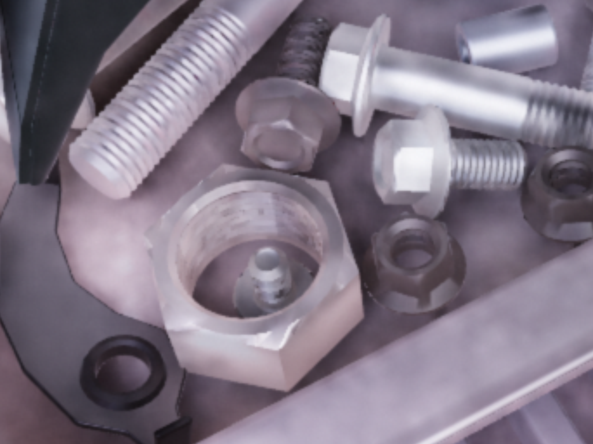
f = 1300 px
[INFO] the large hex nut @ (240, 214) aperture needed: 1.0 inches
